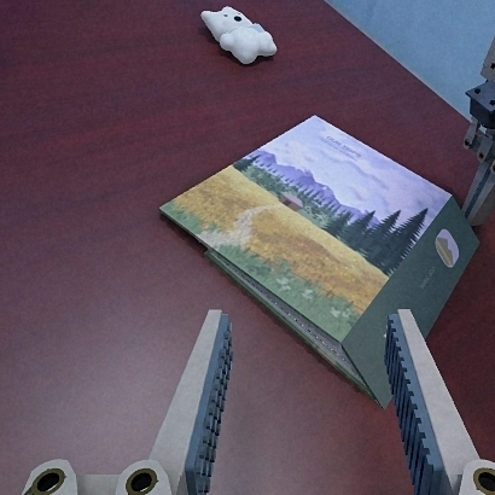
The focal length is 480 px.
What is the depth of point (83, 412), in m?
0.22
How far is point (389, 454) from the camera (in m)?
0.25
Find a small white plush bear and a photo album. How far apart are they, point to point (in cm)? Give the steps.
Small white plush bear: pixel (239, 28), depth ≈ 46.0 cm
Photo album: pixel (303, 226), depth ≈ 32.4 cm
Offset in the image plane ≈ 19.5 cm
Depth offset = 46.0 − 32.4 = 13.6 cm
Total distance = √(offset in the image plane² + depth offset²) = √(19.5² + 13.6²) = 23.8 cm
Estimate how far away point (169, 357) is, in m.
0.25
